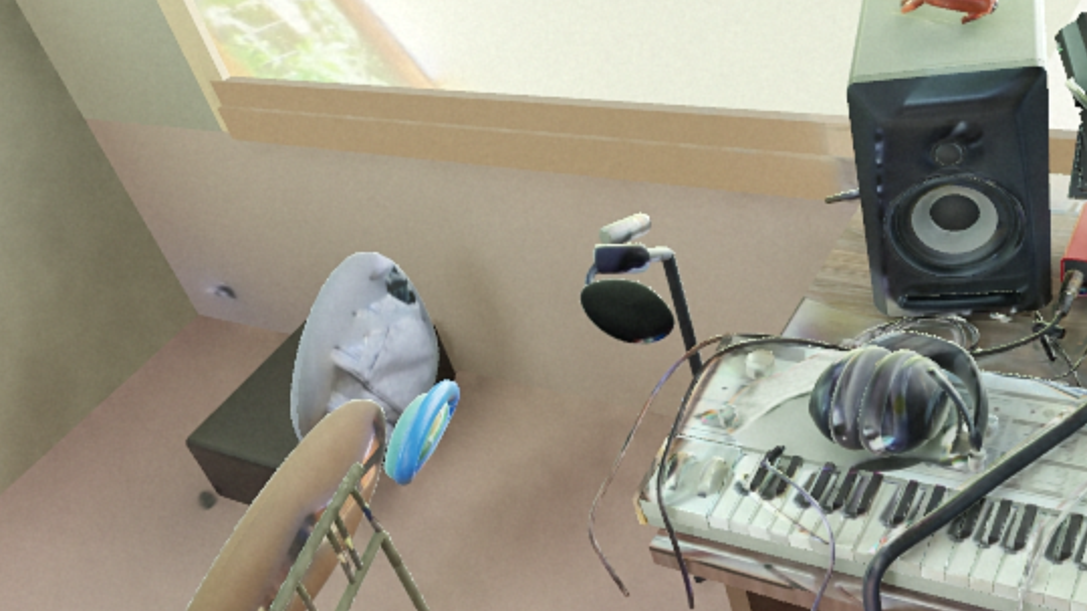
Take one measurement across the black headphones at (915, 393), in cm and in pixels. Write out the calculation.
Actual size ≈ 14.8 cm
Edge pixels: (811, 393), (988, 393)
Apparent size = 988 - 811 = 177 px
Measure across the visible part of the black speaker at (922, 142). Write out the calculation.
Actual size ≈ 17.4 cm
Edge pixels: (853, 145), (1048, 138)
Apparent size = sqrt((1048 - 853)^2 + (145 - 138)^2) = 195 px
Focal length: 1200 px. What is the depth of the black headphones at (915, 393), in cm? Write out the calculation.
Depth = focal length * actual size / apparent size = 1200 * 14.8 / 177 = 100.3 cm
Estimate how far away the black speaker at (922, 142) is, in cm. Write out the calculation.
Depth = focal length * actual size / apparent size = 1200 * 17.4 / 195 = 107.1 cm
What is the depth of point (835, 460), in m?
1.06
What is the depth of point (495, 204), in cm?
220.9
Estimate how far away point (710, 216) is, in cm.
196.2
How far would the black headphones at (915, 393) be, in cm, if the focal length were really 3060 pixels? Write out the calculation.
Depth = focal length * actual size / apparent size = 3060 * 14.8 / 177 = 255.9 cm
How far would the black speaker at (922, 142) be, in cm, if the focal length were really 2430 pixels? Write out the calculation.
Depth = focal length * actual size / apparent size = 2430 * 17.4 / 195 = 216.8 cm
